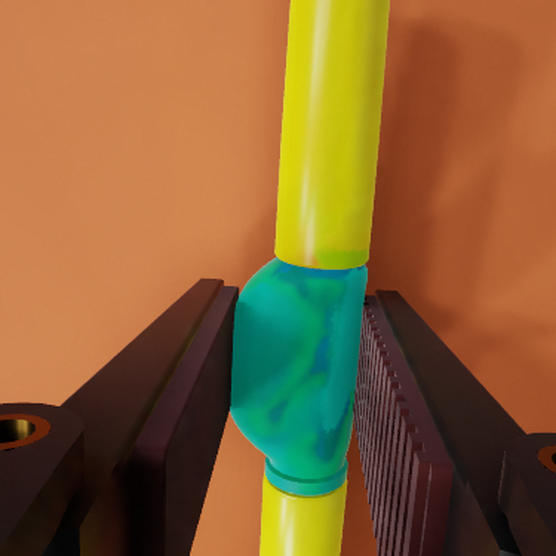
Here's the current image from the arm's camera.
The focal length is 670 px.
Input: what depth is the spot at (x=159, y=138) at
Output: 13.4 centimetres.
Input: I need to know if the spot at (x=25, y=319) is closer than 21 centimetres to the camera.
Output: Yes.
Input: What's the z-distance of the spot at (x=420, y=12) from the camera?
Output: 12.8 centimetres.
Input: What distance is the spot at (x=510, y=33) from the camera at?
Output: 12.8 centimetres.
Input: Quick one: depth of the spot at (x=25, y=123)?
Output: 13.6 centimetres.
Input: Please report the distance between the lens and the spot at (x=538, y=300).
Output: 13.7 centimetres.
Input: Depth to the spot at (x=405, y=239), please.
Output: 13.5 centimetres.
